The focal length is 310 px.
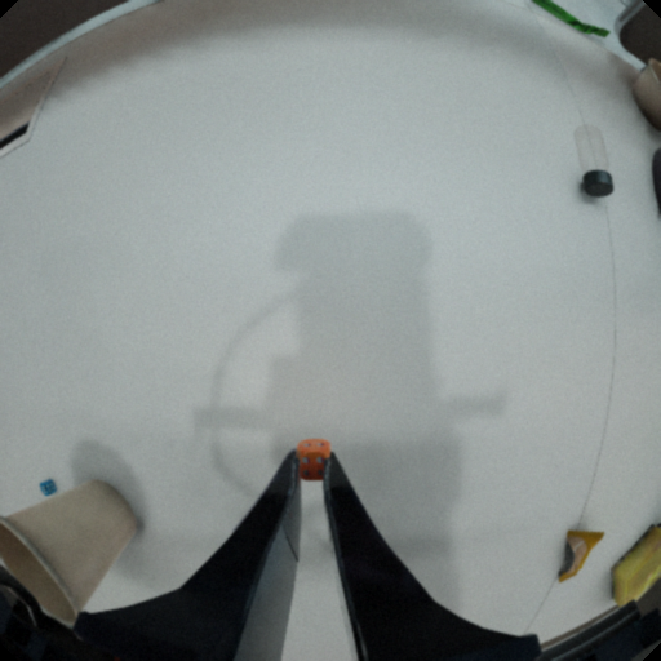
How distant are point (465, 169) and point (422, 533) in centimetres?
22.9

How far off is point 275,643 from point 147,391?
15.5 centimetres

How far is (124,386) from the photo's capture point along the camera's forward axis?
0.545 ft

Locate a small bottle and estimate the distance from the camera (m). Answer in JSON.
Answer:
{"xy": [591, 152], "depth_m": 0.138}

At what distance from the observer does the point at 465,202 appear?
0.528 ft

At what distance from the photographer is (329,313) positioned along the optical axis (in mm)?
163

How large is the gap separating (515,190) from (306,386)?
0.576ft

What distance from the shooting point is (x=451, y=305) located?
16.3cm

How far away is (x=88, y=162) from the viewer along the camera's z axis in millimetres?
162

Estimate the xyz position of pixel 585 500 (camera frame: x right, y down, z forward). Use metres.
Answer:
(0.203, 0.135, 0.165)

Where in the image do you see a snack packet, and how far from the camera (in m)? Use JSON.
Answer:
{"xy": [575, 558], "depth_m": 0.152}

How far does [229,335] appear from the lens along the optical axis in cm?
16.4

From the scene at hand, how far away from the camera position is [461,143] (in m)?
0.16

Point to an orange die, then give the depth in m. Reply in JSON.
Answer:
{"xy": [315, 458], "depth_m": 0.098}

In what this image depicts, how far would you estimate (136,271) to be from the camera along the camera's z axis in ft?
0.54

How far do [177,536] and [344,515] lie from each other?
0.18 meters

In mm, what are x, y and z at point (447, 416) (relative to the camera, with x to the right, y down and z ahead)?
(66, 48, 164)
